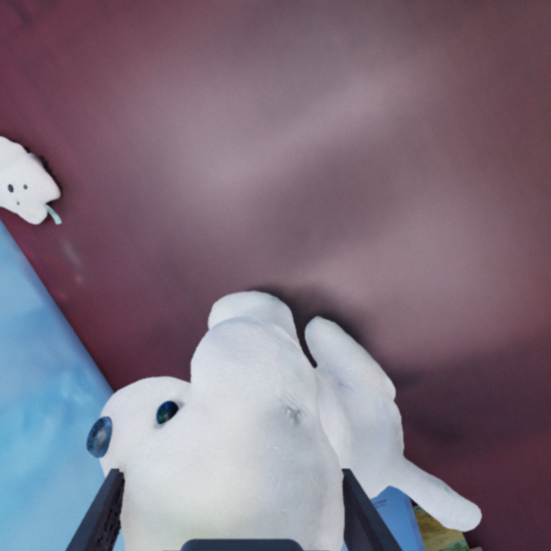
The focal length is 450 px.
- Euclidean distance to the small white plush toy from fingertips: 30 centimetres.
